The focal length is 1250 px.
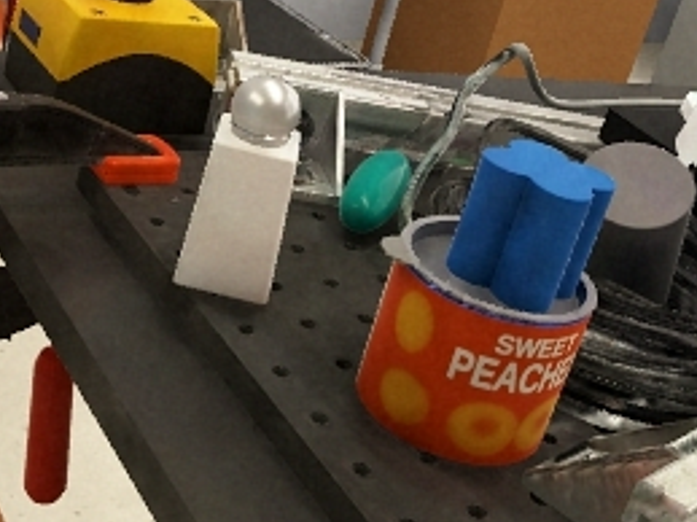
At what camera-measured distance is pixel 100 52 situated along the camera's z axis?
552mm

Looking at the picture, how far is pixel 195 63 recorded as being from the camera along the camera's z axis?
22.87 inches

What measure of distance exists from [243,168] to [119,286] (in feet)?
0.23

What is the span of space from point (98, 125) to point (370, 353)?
0.530 feet

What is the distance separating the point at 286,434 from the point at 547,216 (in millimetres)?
105

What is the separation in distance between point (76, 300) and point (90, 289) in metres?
0.01

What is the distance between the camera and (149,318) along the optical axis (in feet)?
1.46

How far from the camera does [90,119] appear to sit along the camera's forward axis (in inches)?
19.32

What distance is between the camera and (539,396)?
39.1 centimetres

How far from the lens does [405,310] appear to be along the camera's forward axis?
0.39 m

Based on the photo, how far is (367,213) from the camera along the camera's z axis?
505mm

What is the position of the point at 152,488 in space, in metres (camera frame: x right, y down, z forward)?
(-0.060, 0.069, 0.380)

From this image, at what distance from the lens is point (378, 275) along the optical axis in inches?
19.48

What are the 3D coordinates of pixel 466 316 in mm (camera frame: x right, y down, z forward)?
(35, 16, 373)
